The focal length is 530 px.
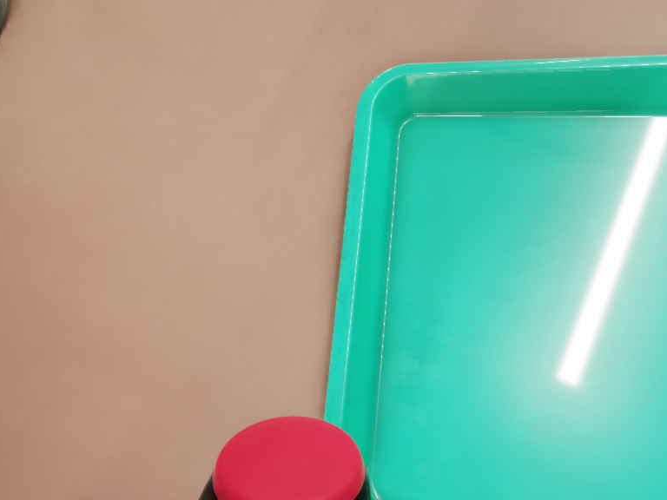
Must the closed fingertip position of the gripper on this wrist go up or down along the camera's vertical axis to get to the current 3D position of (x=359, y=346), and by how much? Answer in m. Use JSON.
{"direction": "up", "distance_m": 0.023}

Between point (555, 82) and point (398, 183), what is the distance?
0.326 feet

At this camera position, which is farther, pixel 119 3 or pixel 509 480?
pixel 119 3

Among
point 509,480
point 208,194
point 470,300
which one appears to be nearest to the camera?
point 509,480

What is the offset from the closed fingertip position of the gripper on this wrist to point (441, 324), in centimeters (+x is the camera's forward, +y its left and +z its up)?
(12.6, -6.8, 3.3)

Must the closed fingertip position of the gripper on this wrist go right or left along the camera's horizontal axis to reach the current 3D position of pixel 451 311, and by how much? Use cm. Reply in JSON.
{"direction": "right", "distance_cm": 7.3}

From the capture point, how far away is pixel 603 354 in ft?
0.840

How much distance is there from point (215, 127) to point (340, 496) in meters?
0.275

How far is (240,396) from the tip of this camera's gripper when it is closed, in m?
0.150

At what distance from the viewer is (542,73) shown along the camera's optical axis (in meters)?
0.277

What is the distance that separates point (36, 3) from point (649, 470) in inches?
20.09

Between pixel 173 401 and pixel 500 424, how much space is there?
180mm

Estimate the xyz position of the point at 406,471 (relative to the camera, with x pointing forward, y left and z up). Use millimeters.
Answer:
(262, -37, -111)

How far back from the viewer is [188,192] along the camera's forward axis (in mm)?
339

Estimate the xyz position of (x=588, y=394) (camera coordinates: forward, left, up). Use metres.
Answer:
(0.253, -0.124, -0.070)

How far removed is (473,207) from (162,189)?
0.645 ft

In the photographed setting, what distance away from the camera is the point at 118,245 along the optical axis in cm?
34.0

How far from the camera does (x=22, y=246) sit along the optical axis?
35.7 cm

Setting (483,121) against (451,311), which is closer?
(451,311)

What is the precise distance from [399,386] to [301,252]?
0.095 m

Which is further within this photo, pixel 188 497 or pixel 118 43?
pixel 118 43

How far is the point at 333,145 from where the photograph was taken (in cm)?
32.4

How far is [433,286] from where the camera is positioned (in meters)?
0.284

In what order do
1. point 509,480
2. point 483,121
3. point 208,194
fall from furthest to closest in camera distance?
1. point 208,194
2. point 483,121
3. point 509,480

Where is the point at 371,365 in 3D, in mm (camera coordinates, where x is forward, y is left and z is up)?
(274, -20, -61)

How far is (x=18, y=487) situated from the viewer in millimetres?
311

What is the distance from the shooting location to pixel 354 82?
33.2 centimetres
